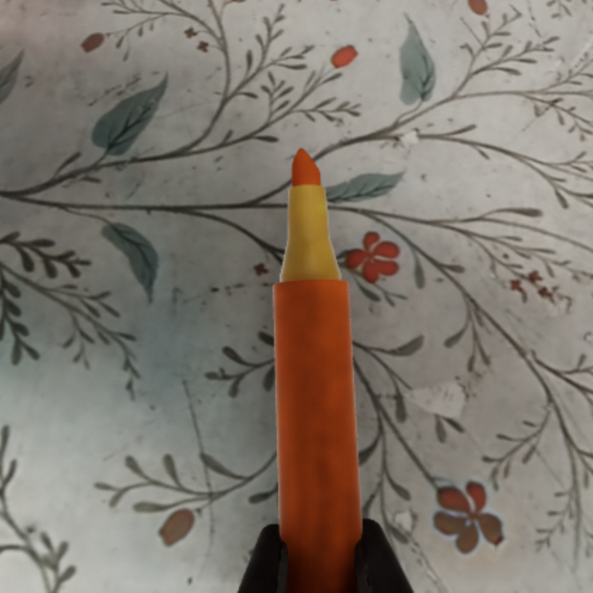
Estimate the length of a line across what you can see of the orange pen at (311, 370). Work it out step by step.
Actual size: about 1.4 cm
Opposite edges: (275, 371), (353, 369)
Size in the image = sqrt((353 - 275)^2 + (371 - 369)^2) = 78 px
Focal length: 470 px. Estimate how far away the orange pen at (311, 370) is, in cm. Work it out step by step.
Distance = focal length * actual size / size in the image = 470 * 1.4 / 78 = 8.4 cm
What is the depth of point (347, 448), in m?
0.081
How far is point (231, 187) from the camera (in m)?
0.145
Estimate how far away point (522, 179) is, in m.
0.145
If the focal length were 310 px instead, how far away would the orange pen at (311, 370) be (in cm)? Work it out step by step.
Distance = focal length * actual size / size in the image = 310 * 1.4 / 78 = 5.6 cm
